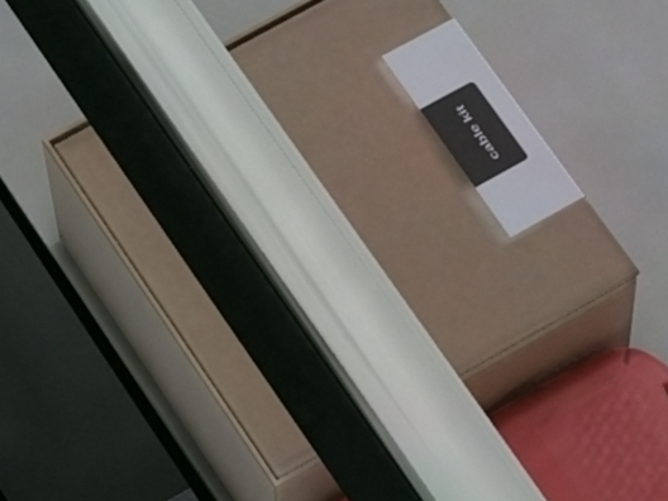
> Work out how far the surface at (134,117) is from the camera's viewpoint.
Approximately 1.99 meters
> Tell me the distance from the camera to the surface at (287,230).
Approximately 1.93 meters
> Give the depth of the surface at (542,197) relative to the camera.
Approximately 2.28 meters
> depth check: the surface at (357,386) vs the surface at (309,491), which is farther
The surface at (309,491)
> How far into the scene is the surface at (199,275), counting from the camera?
Approximately 2.04 meters
